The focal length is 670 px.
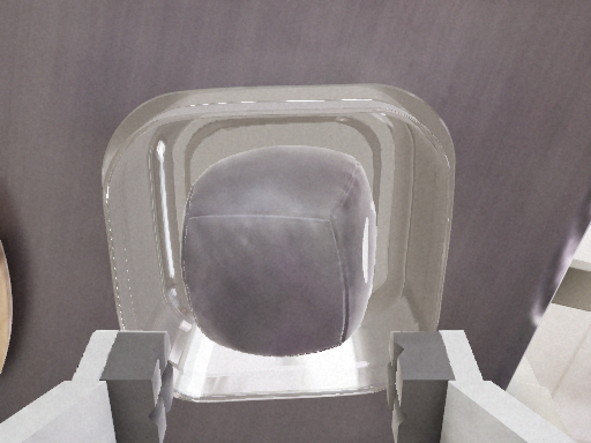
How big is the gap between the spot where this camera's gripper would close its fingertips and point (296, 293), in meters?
0.015

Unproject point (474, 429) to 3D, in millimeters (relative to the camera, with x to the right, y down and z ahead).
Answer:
(31, 36, 117)

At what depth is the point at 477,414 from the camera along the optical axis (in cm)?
11.6

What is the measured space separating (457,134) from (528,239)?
4.1 cm

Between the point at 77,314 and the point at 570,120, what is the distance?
6.19 inches

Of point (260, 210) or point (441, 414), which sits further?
point (260, 210)

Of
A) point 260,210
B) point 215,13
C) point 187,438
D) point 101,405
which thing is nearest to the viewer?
point 101,405

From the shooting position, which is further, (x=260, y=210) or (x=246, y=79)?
(x=246, y=79)

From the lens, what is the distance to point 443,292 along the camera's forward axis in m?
0.209

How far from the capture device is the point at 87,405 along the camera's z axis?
0.386ft

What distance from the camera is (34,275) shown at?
206 millimetres

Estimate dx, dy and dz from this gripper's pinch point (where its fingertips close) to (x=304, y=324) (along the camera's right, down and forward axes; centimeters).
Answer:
(0.5, -0.4, 1.3)

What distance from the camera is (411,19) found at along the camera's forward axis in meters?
0.170

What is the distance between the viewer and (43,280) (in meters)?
0.207

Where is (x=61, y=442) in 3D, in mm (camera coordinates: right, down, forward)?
(-40, 37, 114)

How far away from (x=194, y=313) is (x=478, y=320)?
9.7 cm

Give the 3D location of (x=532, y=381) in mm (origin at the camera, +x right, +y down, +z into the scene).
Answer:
(232, 156, 659)

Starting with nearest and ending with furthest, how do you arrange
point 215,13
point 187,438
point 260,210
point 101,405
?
point 101,405 → point 260,210 → point 215,13 → point 187,438

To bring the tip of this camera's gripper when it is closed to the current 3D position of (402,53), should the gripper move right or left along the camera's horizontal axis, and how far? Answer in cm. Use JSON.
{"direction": "right", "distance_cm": 3.1}

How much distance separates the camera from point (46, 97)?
180 mm

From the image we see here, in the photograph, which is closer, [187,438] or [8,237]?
[8,237]

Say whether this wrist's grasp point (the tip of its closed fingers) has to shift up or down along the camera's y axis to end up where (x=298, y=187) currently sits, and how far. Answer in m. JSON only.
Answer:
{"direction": "up", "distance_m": 0.035}

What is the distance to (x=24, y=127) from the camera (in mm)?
184

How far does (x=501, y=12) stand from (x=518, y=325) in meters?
0.099

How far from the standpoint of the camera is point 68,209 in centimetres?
19.6

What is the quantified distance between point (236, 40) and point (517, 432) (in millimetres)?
115

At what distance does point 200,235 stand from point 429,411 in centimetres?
6.3
